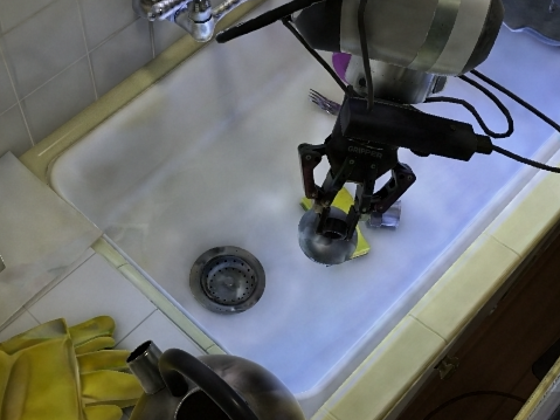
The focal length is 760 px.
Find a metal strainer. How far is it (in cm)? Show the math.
Position in the image: (230, 287)
Endpoints: (202, 280), (254, 280)
Size in pixels = 254 - 202 = 52 px
Real size: about 7.8 cm
Distance from the camera = focal length * real size / size in pixels = 760 * 7.8 / 52 = 114.0 cm
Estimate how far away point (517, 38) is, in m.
1.189
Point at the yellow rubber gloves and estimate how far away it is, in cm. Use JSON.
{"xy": [0, 400], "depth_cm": 80.2}
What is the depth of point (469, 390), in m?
1.797
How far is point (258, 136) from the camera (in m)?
1.259
